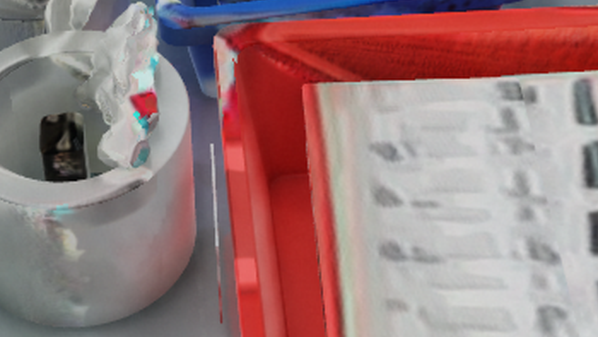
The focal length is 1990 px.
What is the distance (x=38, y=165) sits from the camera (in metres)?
0.95

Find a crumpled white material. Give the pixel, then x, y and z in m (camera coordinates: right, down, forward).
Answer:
(117, 82), at (-0.081, -0.038, 0.880)

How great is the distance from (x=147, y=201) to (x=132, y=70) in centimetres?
5.9

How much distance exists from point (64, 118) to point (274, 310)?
0.418ft

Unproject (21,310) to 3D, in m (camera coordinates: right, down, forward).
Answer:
(-0.125, 0.064, 0.900)

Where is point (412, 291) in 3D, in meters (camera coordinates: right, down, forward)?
(0.047, 0.051, 0.826)

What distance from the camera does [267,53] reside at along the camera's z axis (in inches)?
36.21

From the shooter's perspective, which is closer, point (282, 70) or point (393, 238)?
point (393, 238)

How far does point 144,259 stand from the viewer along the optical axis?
34.82 inches

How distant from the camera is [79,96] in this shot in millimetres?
902

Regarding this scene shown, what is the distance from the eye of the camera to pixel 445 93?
904mm

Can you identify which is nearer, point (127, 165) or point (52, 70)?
point (127, 165)

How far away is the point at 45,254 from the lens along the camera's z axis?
86.4 centimetres

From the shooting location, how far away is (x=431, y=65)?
3.049 feet

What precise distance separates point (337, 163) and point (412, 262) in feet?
0.21

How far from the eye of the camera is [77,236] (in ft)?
2.81
